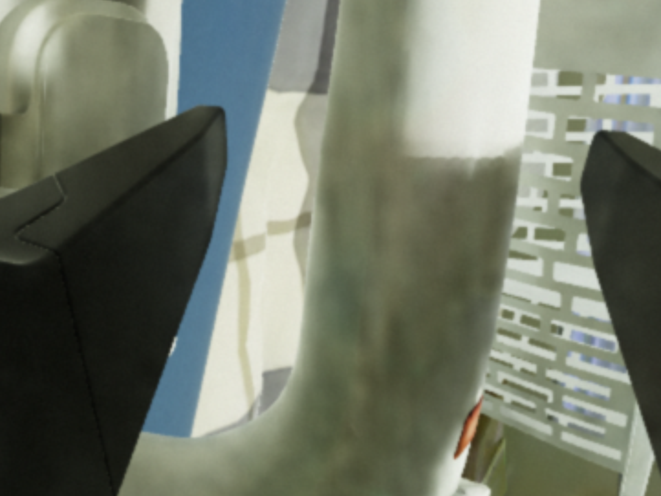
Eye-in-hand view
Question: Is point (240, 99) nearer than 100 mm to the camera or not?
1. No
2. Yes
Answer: 1.

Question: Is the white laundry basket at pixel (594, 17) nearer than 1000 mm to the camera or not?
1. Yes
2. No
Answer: 1.

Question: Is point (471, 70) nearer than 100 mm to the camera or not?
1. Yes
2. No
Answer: 1.

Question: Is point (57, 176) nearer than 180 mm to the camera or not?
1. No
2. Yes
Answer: 2.

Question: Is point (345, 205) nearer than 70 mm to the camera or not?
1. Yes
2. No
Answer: 2.

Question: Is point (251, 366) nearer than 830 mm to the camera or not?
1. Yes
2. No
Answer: 1.

